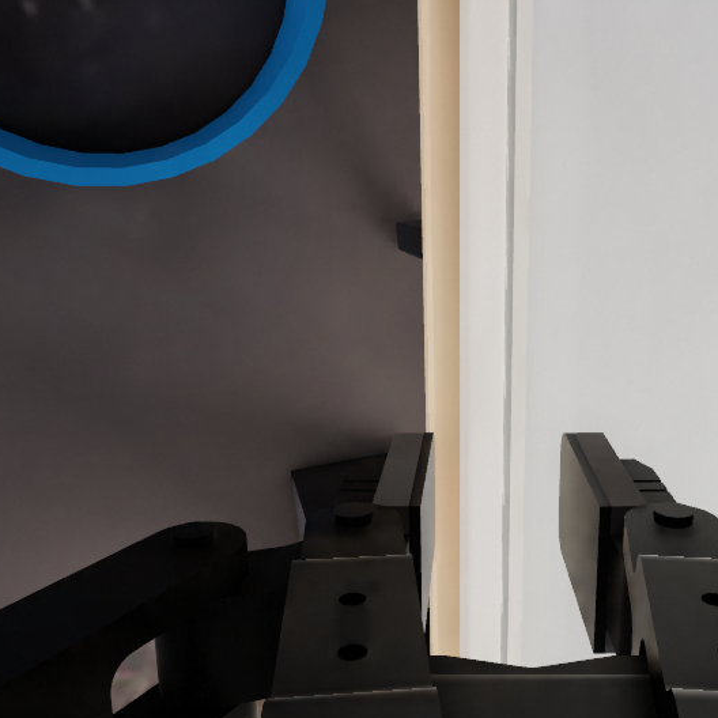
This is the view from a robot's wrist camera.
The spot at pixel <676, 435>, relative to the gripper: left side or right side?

Right

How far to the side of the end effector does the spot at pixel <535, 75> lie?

9 mm right

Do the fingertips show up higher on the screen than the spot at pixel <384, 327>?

No

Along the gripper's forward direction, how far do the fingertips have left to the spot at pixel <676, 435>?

67 mm

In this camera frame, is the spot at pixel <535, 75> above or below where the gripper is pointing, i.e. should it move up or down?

Up

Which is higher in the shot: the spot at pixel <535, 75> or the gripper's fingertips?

The spot at pixel <535, 75>

